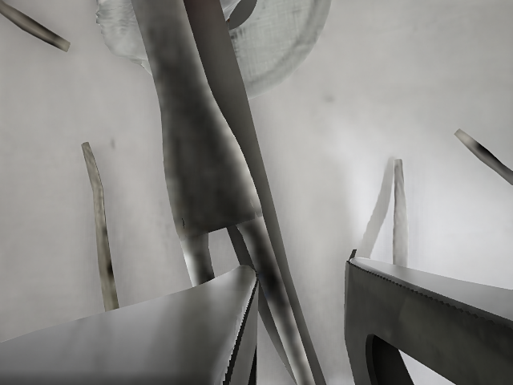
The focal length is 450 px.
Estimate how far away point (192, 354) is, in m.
0.028
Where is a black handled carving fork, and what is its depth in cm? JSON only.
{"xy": [191, 172], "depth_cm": 9.2}
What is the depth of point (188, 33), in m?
0.085
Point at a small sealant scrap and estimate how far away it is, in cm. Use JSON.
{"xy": [38, 31], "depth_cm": 11.7}
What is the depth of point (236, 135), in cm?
9.8
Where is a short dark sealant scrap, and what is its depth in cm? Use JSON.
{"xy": [477, 147], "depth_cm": 10.7}
